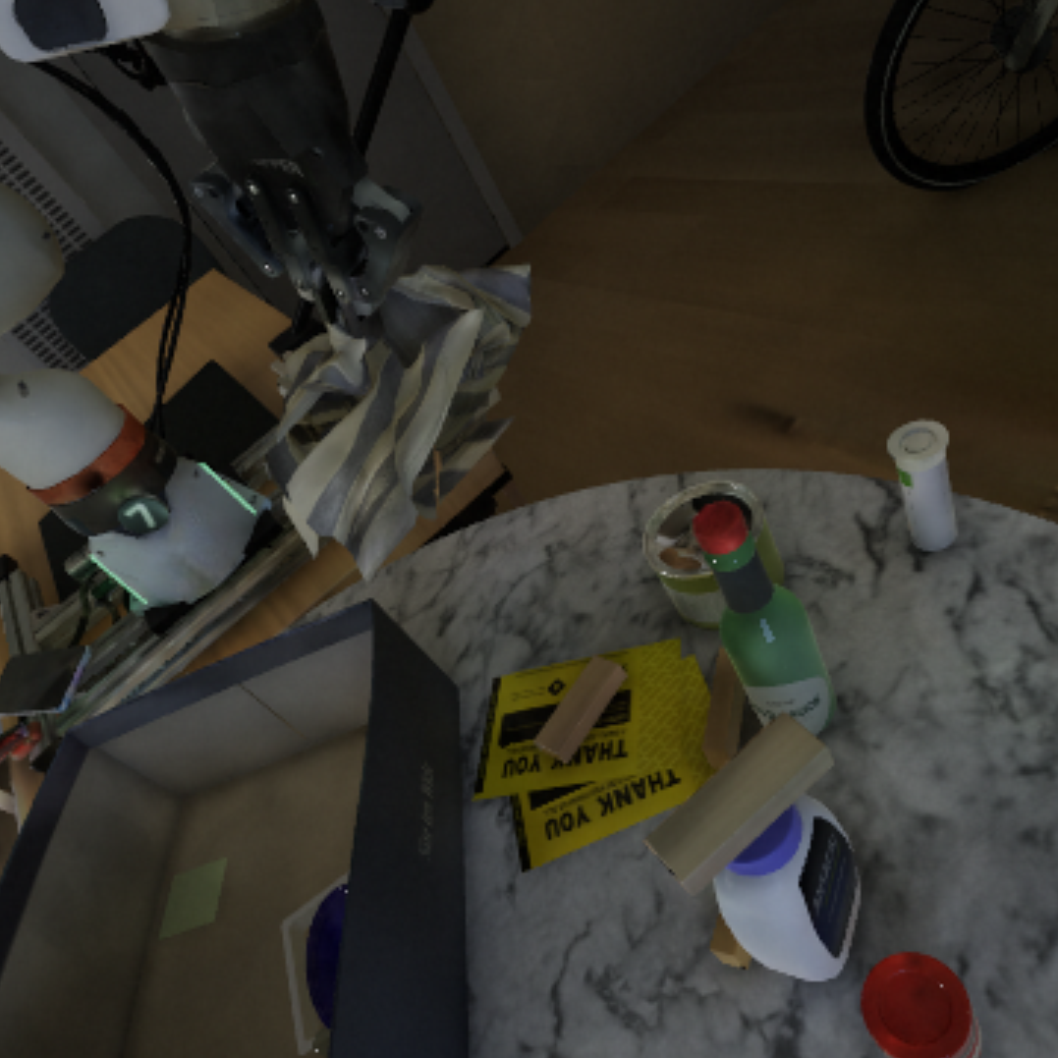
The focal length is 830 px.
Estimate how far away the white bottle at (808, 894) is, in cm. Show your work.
Physical size ≈ 6.7 cm
Edge pixels: (748, 952), (851, 853)
Apparent size = √((851 − 748)² + (952 − 853)²) = 143 px
Distance = focal length × physical size ÷ apparent size = 830 × 6.7 ÷ 143 = 38.9 cm
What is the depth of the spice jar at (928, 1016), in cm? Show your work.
Physical size ≈ 4.3 cm
Edge pixels: (880, 1049), (966, 991)
Apparent size = √((966 − 880)² + (1049 − 991)²) = 104 px
Distance = focal length × physical size ÷ apparent size = 830 × 4.3 ÷ 104 = 34.3 cm
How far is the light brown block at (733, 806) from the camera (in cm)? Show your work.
Physical size ≈ 7.5 cm
Edge pixels: (669, 868), (811, 734)
Apparent size = √((811 − 669)² + (868 − 734)²) = 195 px
Distance = focal length × physical size ÷ apparent size = 830 × 7.5 ÷ 195 = 31.9 cm
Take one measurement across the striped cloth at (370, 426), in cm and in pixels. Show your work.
Physical size ≈ 21.4 cm
Edge pixels: (292, 524), (497, 268)
Apparent size = √((497 − 292)² + (524 − 268)²) = 328 px
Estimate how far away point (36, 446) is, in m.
0.73
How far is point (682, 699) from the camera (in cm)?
55.4
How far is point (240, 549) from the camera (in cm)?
87.8
